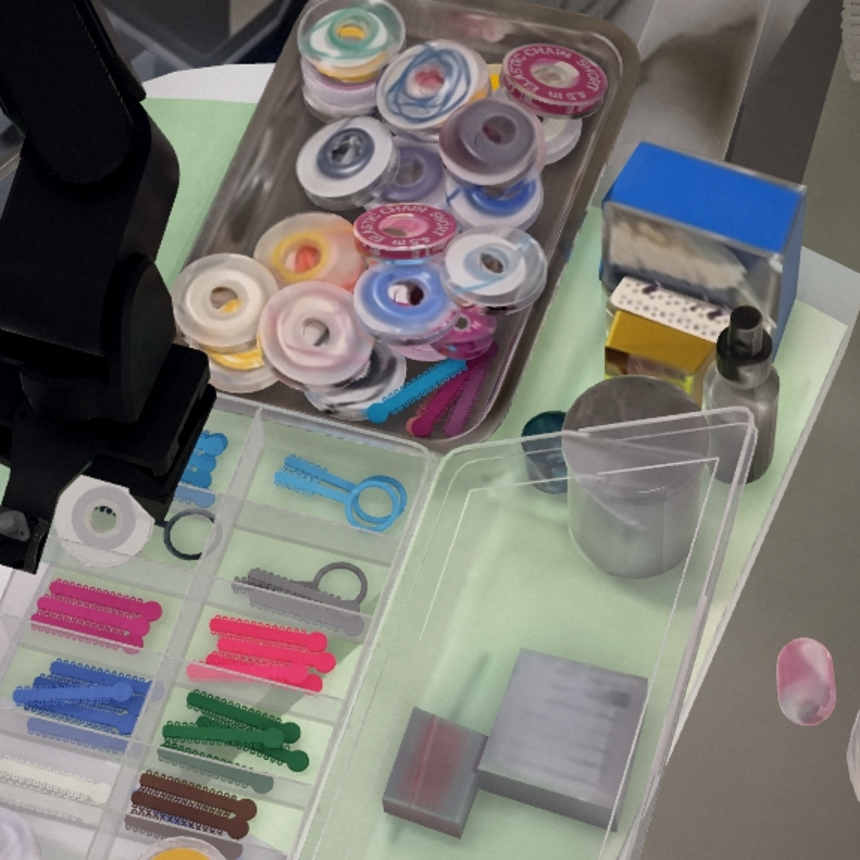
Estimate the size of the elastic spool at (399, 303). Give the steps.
Physical size ≈ 5.1 cm
Opposite edges: (354, 305), (453, 302)
Apparent size = sqrt((453 - 354)^2 + (305 - 302)^2) = 99 px
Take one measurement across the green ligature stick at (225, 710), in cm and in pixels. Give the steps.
Physical size ≈ 6.0 cm
Opposite edges: (186, 696), (299, 736)
Apparent size = sqrt((299 - 186)^2 + (736 - 696)^2) = 120 px
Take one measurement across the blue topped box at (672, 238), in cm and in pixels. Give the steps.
Physical size ≈ 10.5 cm
Opposite edges: (601, 217), (798, 277)
Apparent size = sqrt((798 - 601)^2 + (277 - 217)^2) = 206 px
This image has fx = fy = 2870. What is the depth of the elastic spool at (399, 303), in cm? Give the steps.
Distance = focal length * physical size / apparent size = 2870 * 5.1 / 99 = 147.8 cm
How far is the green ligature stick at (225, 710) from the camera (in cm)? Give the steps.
Distance = focal length * physical size / apparent size = 2870 * 6.0 / 120 = 143.5 cm
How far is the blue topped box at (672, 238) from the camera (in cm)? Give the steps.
Distance = focal length * physical size / apparent size = 2870 * 10.5 / 206 = 146.3 cm
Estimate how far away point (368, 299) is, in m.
1.467
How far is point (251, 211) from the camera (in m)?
1.543
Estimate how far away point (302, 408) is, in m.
1.480
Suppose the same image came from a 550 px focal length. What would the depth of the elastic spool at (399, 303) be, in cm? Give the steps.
Distance = focal length * physical size / apparent size = 550 * 5.1 / 99 = 28.3 cm
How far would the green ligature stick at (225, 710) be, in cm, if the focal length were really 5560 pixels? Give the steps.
Distance = focal length * physical size / apparent size = 5560 * 6.0 / 120 = 278.0 cm
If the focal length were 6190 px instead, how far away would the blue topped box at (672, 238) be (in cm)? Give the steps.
Distance = focal length * physical size / apparent size = 6190 * 10.5 / 206 = 315.5 cm
